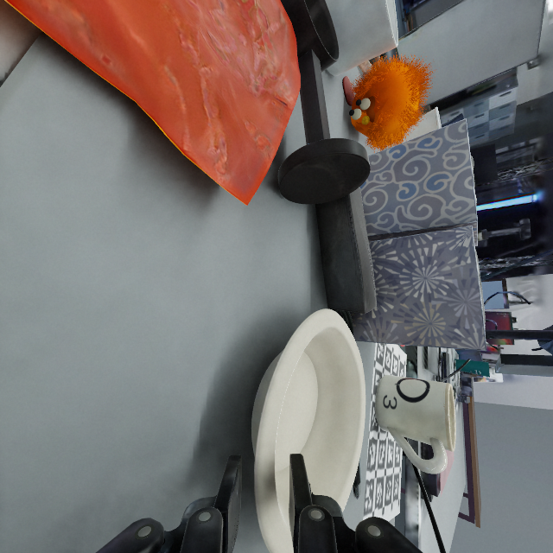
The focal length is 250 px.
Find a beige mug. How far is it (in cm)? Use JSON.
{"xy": [411, 417], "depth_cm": 34.4}
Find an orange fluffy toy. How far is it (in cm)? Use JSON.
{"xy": [382, 117], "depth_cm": 31.6}
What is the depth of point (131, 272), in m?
0.118
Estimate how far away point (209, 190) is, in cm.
15.7
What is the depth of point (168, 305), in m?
0.131
